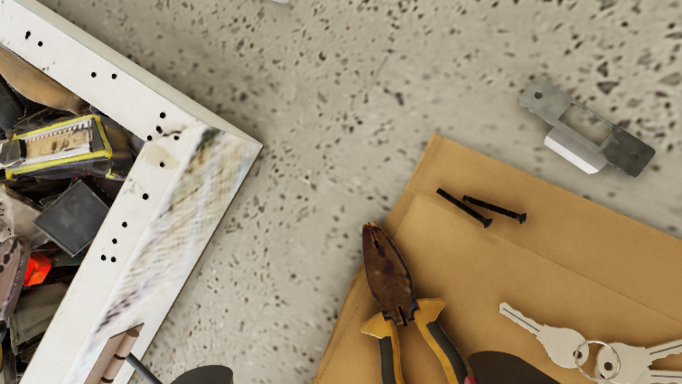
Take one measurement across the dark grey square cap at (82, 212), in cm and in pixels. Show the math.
Physical span: about 4.3 cm
Edges: (51, 240), (104, 194)
Span in the image = sqrt((104 - 51)^2 + (240 - 194)^2) = 70 px
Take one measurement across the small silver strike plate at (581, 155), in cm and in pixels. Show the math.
Physical span: about 3.1 cm
Edges: (565, 158), (595, 112)
Span in the image = sqrt((595 - 565)^2 + (158 - 112)^2) = 55 px
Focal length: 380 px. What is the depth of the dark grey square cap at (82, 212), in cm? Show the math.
Depth = focal length * physical span / span in the image = 380 * 4.3 / 70 = 23.3 cm
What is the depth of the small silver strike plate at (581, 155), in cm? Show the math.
Depth = focal length * physical span / span in the image = 380 * 3.1 / 55 = 21.4 cm
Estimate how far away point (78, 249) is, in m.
0.250
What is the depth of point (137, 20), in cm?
30.4
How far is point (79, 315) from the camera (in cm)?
21.4
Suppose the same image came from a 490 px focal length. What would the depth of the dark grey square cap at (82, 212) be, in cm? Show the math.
Depth = focal length * physical span / span in the image = 490 * 4.3 / 70 = 30.1 cm
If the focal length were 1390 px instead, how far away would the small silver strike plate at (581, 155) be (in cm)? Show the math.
Depth = focal length * physical span / span in the image = 1390 * 3.1 / 55 = 78.3 cm
